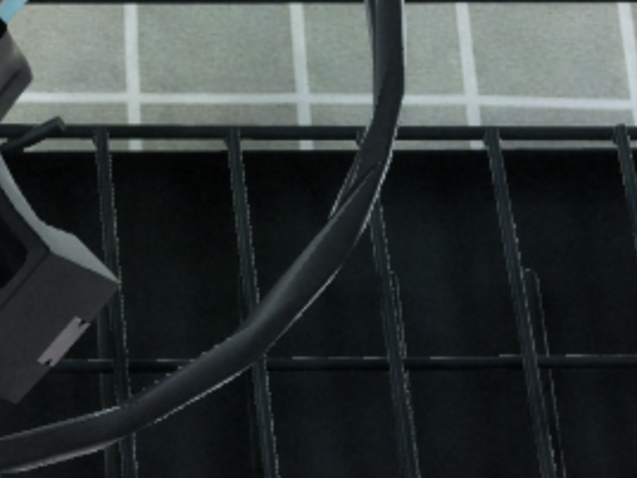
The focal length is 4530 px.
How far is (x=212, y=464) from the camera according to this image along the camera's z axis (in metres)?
0.945

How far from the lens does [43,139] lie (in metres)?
0.975

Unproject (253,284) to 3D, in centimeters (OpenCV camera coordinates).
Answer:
(-1.4, 0.9, 94.8)

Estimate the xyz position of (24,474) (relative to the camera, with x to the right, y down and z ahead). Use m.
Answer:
(-0.061, 0.049, 0.939)

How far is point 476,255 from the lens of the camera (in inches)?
39.02

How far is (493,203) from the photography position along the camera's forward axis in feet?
3.288

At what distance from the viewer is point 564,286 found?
987 mm

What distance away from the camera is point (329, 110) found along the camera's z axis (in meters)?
1.035

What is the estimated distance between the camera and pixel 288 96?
1037 mm

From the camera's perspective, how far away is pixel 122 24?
1.049 m

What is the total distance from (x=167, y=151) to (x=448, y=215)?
0.063 m

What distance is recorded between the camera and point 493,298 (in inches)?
38.70

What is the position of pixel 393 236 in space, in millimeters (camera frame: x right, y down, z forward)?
(16, -1, 993)

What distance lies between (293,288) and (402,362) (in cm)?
44.6
